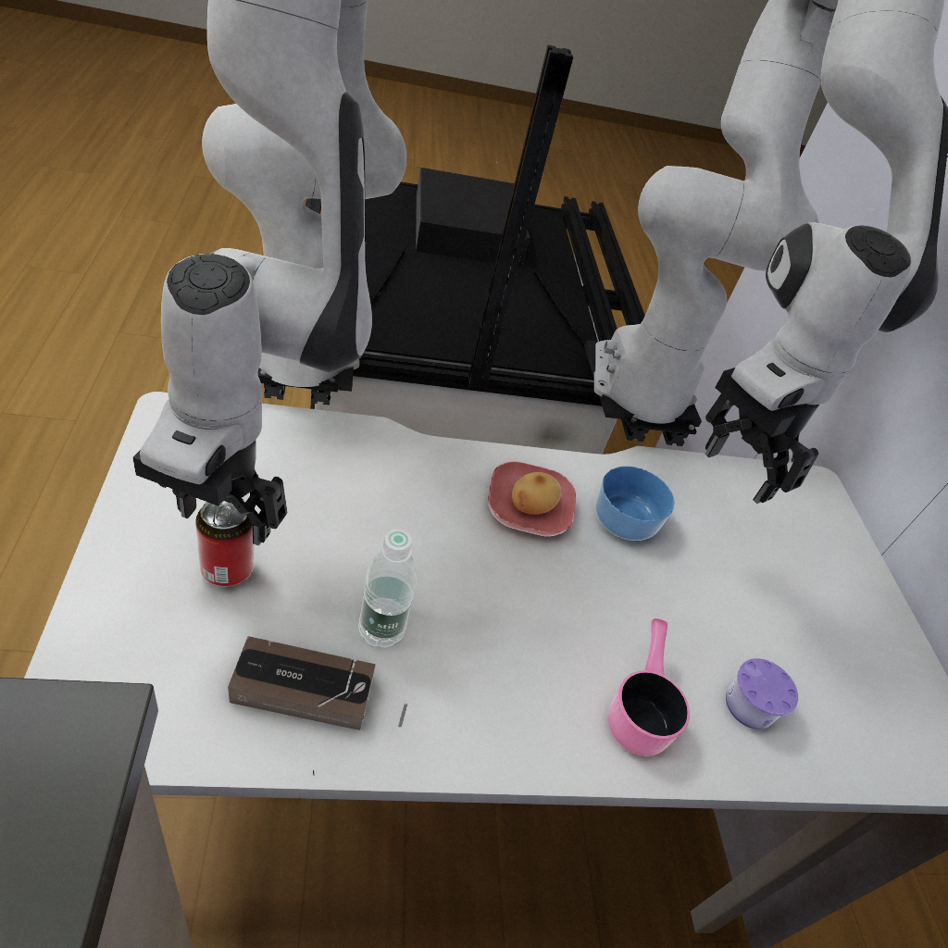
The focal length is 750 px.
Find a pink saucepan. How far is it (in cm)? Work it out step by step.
Pixel: (654, 720)
Edges: (626, 676), (688, 706)
Span in pixels = √((688 - 626)² + (706 - 676)²) = 69 px
Real span ≈ 7.8 cm
Distance = focal length × real span / span in pixels = 750 × 7.8 / 69 = 84.8 cm
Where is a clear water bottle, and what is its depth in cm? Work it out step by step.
Pixel: (393, 601)
Edges: (363, 593), (411, 601)
Span in pixels = √((411 - 363)² + (601 - 593)²) = 49 px
Real span ≈ 5.6 cm
Distance = focal length × real span / span in pixels = 750 × 5.6 / 49 = 85.7 cm
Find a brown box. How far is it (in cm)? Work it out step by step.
Pixel: (286, 689)
Edges: (235, 668), (368, 697)
Span in pixels = √((368 - 235)² + (697 - 668)²) = 136 px
Real span ≈ 15.0 cm
Distance = focal length × real span / span in pixels = 750 × 15.0 / 136 = 82.7 cm
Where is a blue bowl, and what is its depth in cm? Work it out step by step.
Pixel: (636, 507)
Edges: (599, 487), (665, 520)
Span in pixels = √((665 - 599)² + (520 - 487)²) = 74 px
Real span ≈ 10.5 cm
Distance = focal length × real span / span in pixels = 750 × 10.5 / 74 = 106.4 cm
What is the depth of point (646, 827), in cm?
159.3
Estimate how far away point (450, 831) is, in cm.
150.8
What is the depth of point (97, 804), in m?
0.471
